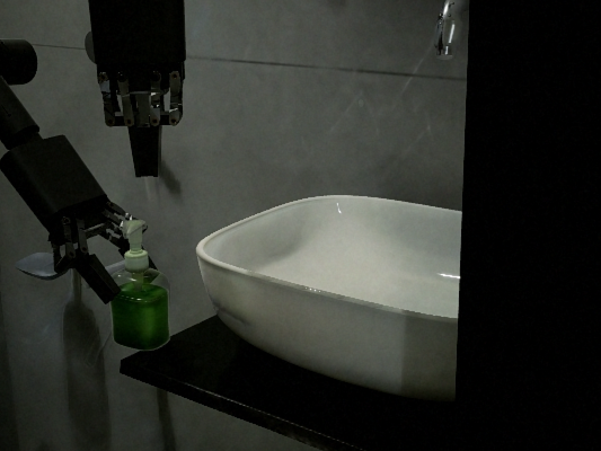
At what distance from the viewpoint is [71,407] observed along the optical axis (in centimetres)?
200.0

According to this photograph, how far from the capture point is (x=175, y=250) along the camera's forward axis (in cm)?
166.6

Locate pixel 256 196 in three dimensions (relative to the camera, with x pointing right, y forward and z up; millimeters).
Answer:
(-72, 1511, 47)

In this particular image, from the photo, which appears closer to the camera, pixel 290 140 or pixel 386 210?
pixel 386 210

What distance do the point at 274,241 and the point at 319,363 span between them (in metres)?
0.276

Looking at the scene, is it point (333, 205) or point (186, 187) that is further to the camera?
point (186, 187)

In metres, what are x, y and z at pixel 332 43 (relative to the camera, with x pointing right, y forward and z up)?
(0.046, 1.345, 0.264)

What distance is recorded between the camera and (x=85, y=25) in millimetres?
1665

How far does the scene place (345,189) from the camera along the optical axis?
139.6 centimetres

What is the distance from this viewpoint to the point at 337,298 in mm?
938

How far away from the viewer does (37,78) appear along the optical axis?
5.865 feet

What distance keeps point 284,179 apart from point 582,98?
3.107 feet

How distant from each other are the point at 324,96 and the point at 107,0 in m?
0.507

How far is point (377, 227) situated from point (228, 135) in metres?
0.359

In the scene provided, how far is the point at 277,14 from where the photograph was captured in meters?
1.392

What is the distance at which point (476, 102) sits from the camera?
1.954ft

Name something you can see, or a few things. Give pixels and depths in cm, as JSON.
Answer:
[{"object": "chrome wall tap", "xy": [454, 26], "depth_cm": 107.7}, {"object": "green soap bottle", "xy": [139, 320], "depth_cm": 105.1}, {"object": "white vessel sink", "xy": [373, 258], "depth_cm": 126.5}]

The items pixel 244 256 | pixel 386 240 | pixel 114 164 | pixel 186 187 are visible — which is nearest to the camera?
pixel 244 256
